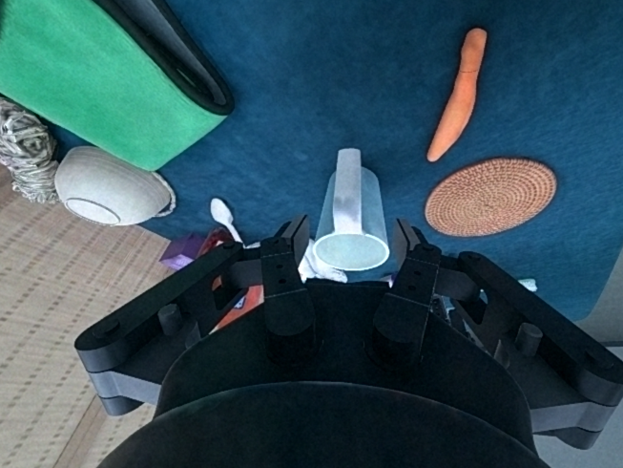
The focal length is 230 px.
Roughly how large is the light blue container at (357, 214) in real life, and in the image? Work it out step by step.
True size ≈ 12.1 cm
Opposite edges: (346, 270), (370, 171)
Size in the image = √((370 - 346)² + (270 - 171)²) = 102 px
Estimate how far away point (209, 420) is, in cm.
2.4
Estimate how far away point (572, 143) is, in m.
0.25
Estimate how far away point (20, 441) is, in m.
0.56
